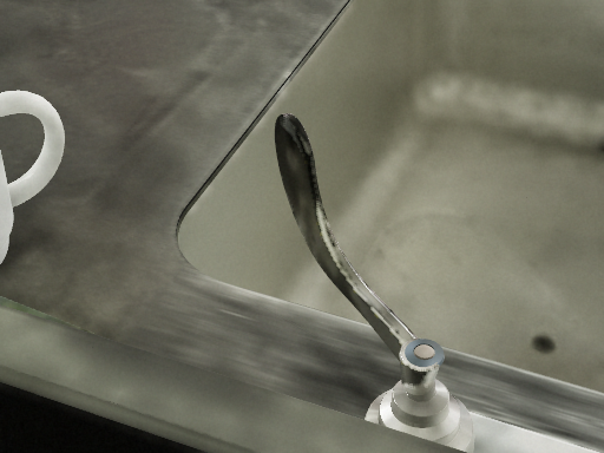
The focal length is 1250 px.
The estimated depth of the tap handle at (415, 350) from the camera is 17.5 inches.
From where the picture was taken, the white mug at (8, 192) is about 22.5 inches away.
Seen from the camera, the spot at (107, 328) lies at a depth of 21.5 inches.
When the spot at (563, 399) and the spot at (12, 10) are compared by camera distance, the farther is the spot at (12, 10).
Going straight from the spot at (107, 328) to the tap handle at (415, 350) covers 6.3 inches.
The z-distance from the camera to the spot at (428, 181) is 33.4 inches.
